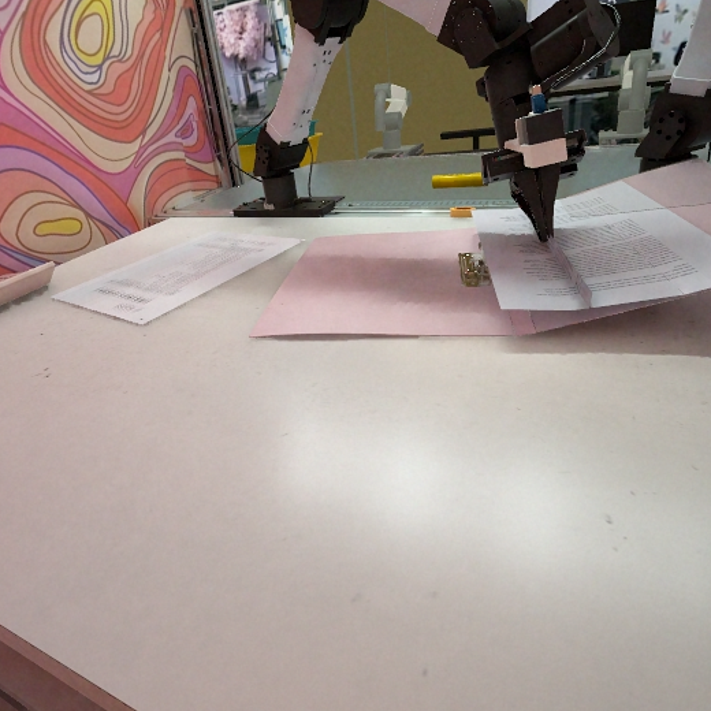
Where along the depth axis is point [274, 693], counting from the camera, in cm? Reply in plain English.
The estimated depth of point [274, 693] from the camera is 20.9 centimeters.
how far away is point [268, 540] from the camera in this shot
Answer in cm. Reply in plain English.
From the viewpoint of this photo, point [268, 540] is 26.9 centimeters away.
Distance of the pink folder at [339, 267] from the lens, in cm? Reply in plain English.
By my estimate, the pink folder at [339, 267] is 59.1 centimeters from the camera.
